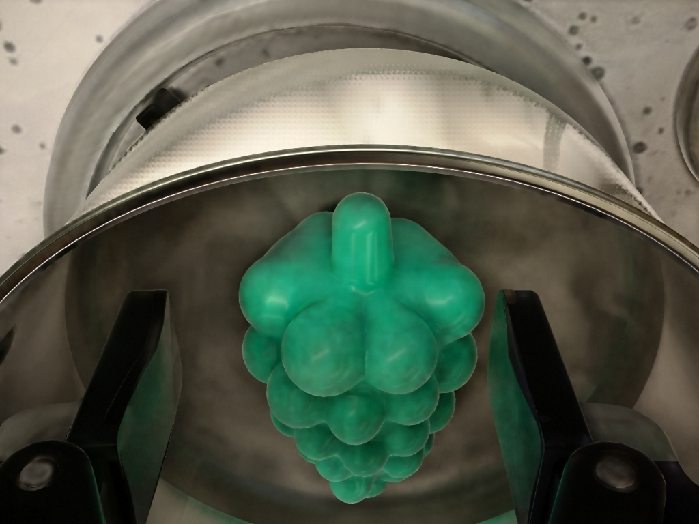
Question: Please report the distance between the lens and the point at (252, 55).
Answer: about 15.7 cm

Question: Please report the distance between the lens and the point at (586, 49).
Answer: about 16.1 cm

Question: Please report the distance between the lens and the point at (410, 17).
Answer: about 14.7 cm

